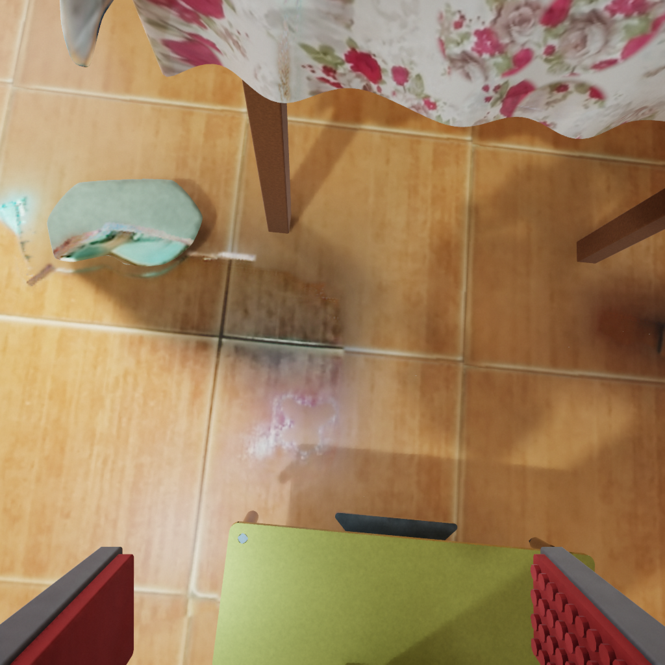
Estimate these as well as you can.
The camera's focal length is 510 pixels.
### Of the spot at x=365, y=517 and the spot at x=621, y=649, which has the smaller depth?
The spot at x=621, y=649.

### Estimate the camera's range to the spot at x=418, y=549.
Approximately 27 inches.

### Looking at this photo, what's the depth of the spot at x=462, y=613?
Approximately 26 inches.

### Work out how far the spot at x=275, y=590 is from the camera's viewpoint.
Approximately 26 inches.

